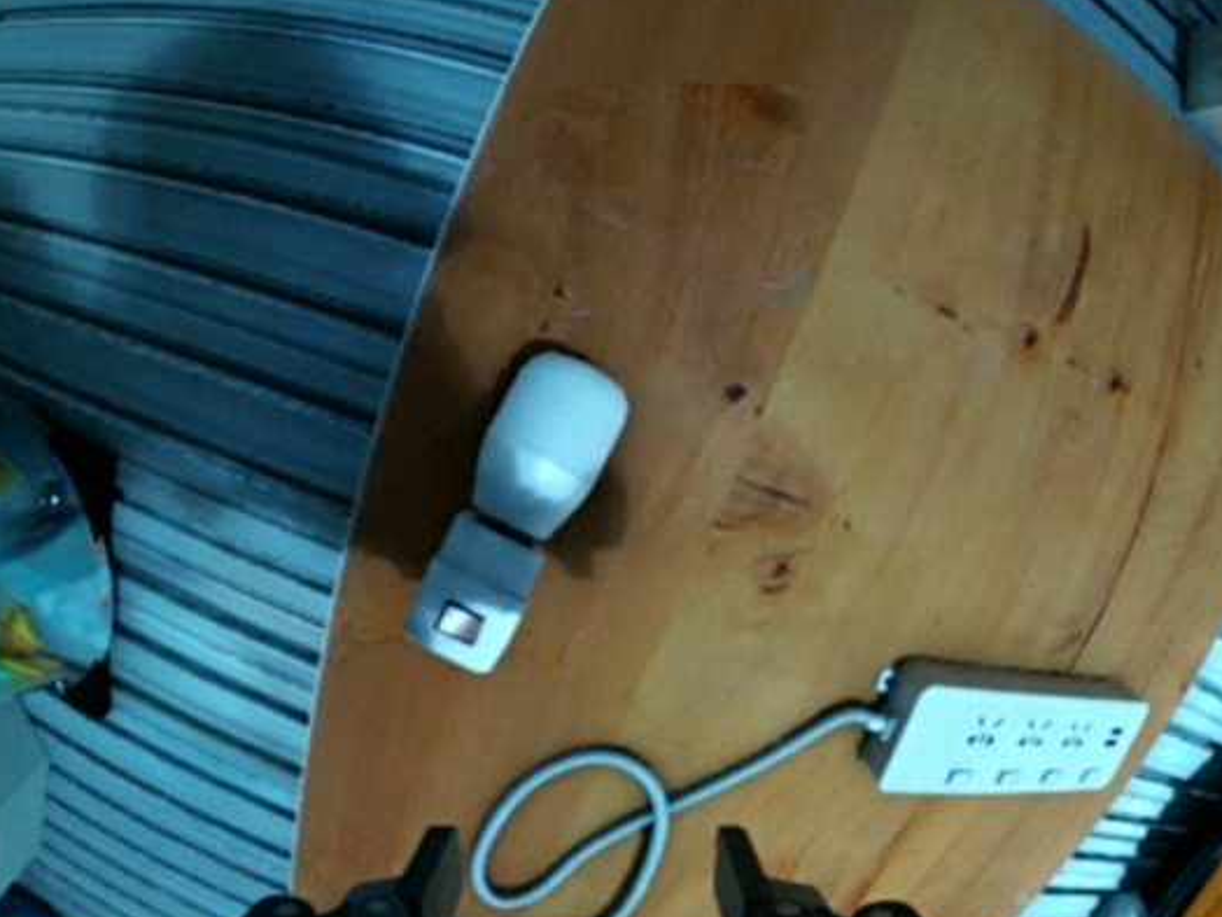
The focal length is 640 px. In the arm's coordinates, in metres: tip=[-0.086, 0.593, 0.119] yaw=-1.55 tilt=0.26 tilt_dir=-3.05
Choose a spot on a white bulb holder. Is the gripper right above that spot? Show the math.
White bulb holder: at (479, 626)
Going straight down, the gripper lands at: (590, 607)
Gap right in the image ≈ -0.040 m
Gap up in the image ≈ 0.025 m (as if seen from straight overhead; perspective puts the point's pixel below the landing spot)
Image right, in the arm's axes = (cos(yaw), sin(yaw)) = (cos(-1.55), sin(-1.55)) = (0.021, -1.000)
Image up, in the arm's axes = (-sin(yaw), cos(yaw)) = (1.000, 0.021)
Move = gap right × image right + gap up × image up = -0.040 × (0.021, -1.000) + 0.025 × (1.000, 0.021) = (0.024, 0.041) m
Goal = tip + move = (-0.086, 0.593) + (0.024, 0.041) = (-0.062, 0.634) m
Distance to move = √(0.024² + 0.041²) = 0.048 m
Lined up (within 0.02 m)? 0.048 ≥ 0.02, so no
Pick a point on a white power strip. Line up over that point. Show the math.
White power strip: at (947, 745)
Going straight down, the gripper lands at: (590, 607)
Gap right in the image ≈ 0.198 m
Gap up in the image ≈ -0.079 m
Image right, in the arm's axes = (cos(yaw), sin(yaw)) = (cos(-1.55), sin(-1.55)) = (0.021, -1.000)
Image up, in the arm's axes = (-sin(yaw), cos(yaw)) = (1.000, 0.021)
Move = gap right × image right + gap up × image up = 0.198 × (0.021, -1.000) + (-0.079) × (1.000, 0.021) = (-0.075, -0.200) m
Goal = tip + move = (-0.086, 0.593) + (-0.075, -0.200) = (-0.161, 0.393) m
Distance to move = √((-0.075)² + (-0.200)²) = 0.214 m
Lined up before the move (within 0.02 m)? 0.214 ≥ 0.02, so no
